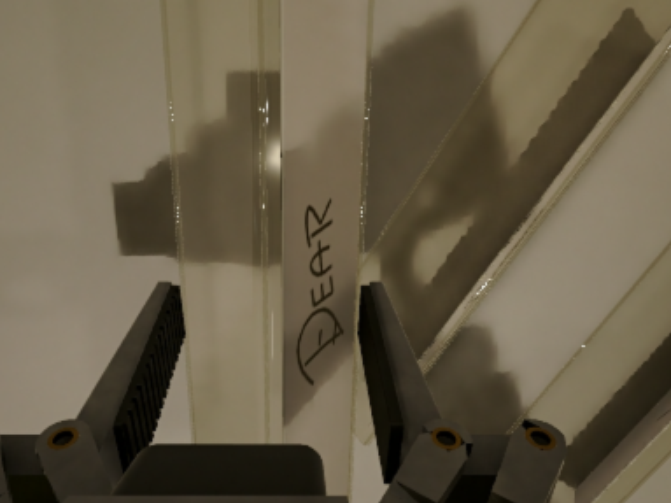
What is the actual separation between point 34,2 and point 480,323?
0.240 metres

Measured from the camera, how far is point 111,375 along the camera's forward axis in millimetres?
126

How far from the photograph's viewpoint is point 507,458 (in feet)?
0.343

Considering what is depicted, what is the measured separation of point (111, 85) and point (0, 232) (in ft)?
0.279

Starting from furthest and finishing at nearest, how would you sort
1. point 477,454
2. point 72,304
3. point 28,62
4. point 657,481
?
point 657,481, point 72,304, point 28,62, point 477,454

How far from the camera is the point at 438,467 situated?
3.99 inches

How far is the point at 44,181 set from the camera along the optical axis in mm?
218

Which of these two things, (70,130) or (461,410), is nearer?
(70,130)

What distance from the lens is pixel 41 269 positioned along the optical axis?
0.757ft

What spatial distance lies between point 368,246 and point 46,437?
0.540 ft

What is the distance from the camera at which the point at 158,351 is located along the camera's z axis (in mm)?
141

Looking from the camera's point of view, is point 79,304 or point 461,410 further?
point 461,410

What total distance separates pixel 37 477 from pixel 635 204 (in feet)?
0.839

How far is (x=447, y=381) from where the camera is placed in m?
0.273

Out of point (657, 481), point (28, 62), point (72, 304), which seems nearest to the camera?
point (28, 62)

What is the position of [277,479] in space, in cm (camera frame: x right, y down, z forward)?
(-0.6, 2.5, 5.6)

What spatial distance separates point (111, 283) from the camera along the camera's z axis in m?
0.236

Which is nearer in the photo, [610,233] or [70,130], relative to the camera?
[70,130]

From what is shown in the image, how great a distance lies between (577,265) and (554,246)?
16 mm

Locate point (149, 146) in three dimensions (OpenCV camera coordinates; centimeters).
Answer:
(-8.0, -4.5, 21.7)

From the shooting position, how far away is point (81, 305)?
23.9 centimetres

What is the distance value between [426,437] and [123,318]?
0.182 meters

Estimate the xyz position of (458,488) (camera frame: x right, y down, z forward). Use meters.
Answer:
(0.025, 0.048, 0.107)
